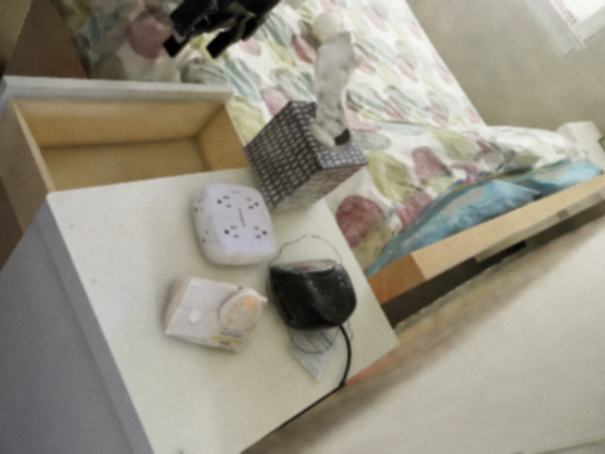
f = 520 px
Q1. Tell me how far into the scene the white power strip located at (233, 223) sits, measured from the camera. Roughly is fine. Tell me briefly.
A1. Close to 0.69 metres.

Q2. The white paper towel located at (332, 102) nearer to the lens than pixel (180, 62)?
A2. yes

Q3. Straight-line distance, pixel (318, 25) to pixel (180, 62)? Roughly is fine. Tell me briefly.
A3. Estimated: 0.61 metres.

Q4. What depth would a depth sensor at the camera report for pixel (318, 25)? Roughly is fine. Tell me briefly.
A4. I'd say 1.71 metres.

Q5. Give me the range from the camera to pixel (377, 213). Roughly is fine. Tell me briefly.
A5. Maybe 1.03 metres.

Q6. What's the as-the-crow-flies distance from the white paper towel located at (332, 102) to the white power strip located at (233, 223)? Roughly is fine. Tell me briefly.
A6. approx 0.24 metres

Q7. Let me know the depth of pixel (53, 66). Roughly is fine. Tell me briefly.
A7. It's roughly 1.53 metres from the lens.

